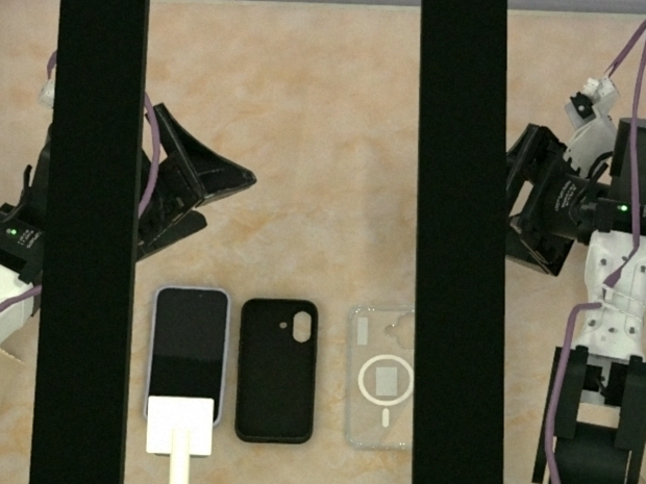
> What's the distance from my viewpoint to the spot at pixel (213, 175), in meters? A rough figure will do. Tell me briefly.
3.8m or so.
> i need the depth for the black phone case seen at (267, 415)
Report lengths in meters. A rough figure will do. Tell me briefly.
4.1m, roughly.
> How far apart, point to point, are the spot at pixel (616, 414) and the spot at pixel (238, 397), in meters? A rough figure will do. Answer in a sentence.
That's roughly 0.4m.
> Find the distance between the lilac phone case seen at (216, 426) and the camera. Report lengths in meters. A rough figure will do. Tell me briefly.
4.1m.
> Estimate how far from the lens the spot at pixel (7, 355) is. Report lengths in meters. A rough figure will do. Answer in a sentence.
It's 4.1m away.
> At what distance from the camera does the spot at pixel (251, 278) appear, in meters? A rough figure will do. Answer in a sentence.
The depth is 4.1m.
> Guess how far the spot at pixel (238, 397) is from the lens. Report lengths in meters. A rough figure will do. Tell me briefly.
4.1m or so.
